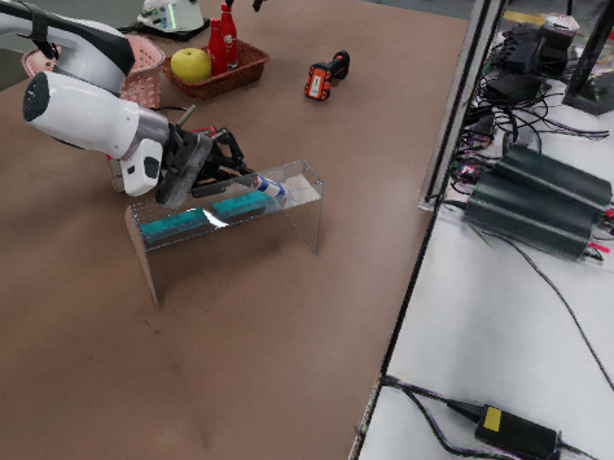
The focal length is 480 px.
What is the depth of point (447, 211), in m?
1.046
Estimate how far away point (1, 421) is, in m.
0.666
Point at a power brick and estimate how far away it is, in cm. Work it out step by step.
Position in the image: (527, 433)
Edges: (494, 441), (505, 412)
Apparent size = sqrt((505 - 494)**2 + (441 - 412)**2) = 31 px
Physical size ~ 4.4 cm
Depth = focal length * physical size / apparent size = 480 * 4.4 / 31 = 68.1 cm
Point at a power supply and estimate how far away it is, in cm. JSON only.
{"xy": [498, 205], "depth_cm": 98.7}
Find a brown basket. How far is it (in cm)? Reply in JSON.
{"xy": [196, 91], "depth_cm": 129.8}
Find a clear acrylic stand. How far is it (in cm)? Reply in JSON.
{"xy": [295, 198], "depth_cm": 79.8}
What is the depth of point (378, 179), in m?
1.113
